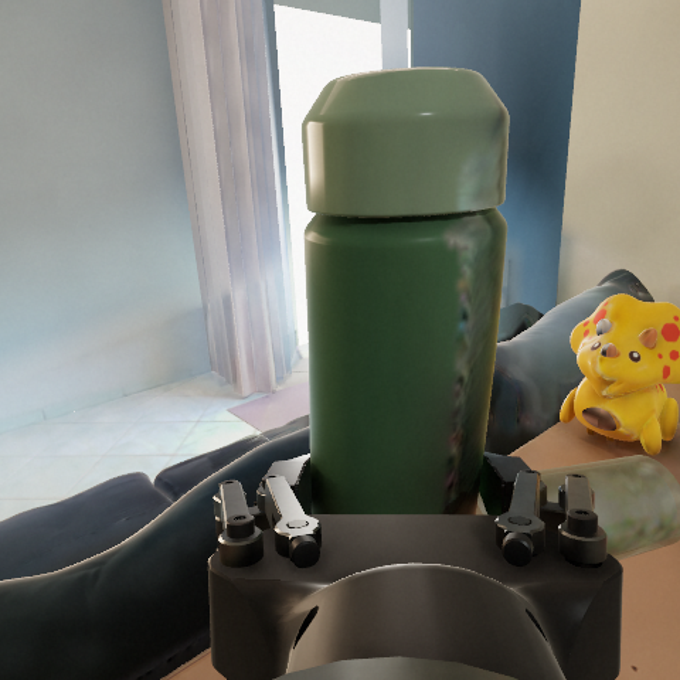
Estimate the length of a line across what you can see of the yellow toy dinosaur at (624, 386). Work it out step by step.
Physical size ≈ 12.5 cm
Edge pixels: (607, 439), (653, 303)
Apparent size = √((653 − 607)² + (439 − 303)²) = 144 px
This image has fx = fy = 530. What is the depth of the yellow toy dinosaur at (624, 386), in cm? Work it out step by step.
Distance from the camera = focal length × physical size / apparent size = 530 × 12.5 / 144 = 46.0 cm
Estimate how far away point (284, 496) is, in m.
0.14
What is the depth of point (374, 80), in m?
0.14
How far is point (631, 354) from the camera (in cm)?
42.5
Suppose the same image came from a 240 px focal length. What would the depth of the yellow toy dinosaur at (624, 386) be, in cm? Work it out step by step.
Distance from the camera = focal length × physical size / apparent size = 240 × 12.5 / 144 = 20.8 cm
